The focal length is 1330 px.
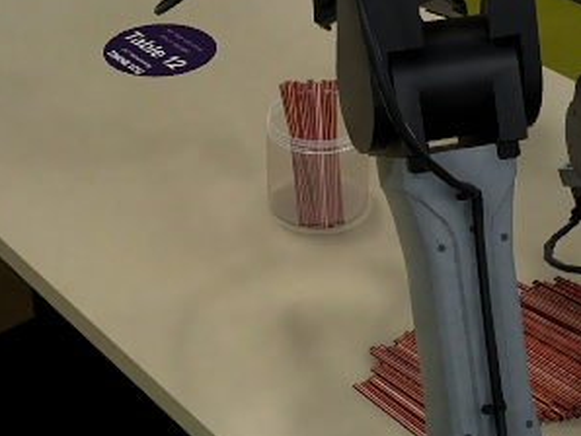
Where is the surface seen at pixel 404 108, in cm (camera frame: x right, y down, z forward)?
(5.6, -5.4, 64.9)

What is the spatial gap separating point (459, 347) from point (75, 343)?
137.2 centimetres

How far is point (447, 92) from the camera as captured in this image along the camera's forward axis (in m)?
0.654

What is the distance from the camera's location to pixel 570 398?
0.977m

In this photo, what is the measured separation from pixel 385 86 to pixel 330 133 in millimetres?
593

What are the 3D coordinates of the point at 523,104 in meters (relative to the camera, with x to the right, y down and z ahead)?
(0.117, -0.057, 0.663)

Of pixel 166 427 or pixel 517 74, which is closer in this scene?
pixel 517 74

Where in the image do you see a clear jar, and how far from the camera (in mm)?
(320, 189), 1144 mm

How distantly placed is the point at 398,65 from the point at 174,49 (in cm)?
82.5

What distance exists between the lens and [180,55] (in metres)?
1.436

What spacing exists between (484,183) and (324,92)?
533 mm

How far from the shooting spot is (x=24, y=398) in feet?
6.771

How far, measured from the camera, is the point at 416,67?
0.650 m

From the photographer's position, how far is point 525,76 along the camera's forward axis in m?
0.662

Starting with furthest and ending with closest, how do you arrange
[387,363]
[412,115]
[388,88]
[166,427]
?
[166,427] → [387,363] → [412,115] → [388,88]

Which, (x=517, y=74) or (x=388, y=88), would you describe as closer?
(x=388, y=88)

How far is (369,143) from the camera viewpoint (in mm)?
663

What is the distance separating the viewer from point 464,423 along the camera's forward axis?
26.51 inches
